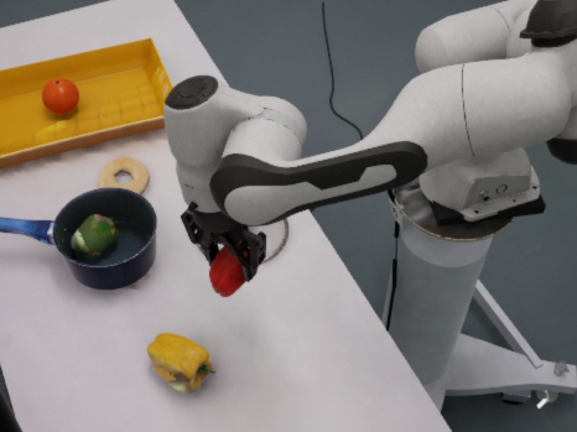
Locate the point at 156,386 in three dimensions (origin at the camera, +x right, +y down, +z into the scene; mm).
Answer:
(-206, 267, 1293)

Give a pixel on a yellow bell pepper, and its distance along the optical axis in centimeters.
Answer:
(193, 362), 124.7 centimeters

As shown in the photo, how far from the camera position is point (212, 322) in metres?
1.371

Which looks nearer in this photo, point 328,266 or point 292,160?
point 292,160

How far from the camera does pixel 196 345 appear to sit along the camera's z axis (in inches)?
49.88

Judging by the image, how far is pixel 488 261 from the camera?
2.404 meters

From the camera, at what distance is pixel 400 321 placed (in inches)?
72.17

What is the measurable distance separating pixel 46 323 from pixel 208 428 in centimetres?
33.4

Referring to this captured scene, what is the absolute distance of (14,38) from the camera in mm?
1848

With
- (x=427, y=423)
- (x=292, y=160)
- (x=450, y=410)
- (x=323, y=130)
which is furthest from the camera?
(x=323, y=130)

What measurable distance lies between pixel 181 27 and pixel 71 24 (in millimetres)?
251

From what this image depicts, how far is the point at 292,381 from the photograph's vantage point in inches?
51.24

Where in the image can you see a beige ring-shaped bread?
(129, 166)

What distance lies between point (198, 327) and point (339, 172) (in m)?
0.523

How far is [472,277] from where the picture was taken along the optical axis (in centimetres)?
168.3

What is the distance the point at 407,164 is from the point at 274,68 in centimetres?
207.9

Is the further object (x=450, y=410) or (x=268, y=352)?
(x=450, y=410)

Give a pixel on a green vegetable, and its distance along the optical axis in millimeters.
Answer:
(104, 235), 1422 millimeters

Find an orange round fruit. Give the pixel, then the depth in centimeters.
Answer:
[56,98], 163.5 centimeters

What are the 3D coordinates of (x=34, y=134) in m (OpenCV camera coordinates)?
(-0.505, -0.162, 1.649)

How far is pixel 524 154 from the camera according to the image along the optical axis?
1.519 metres
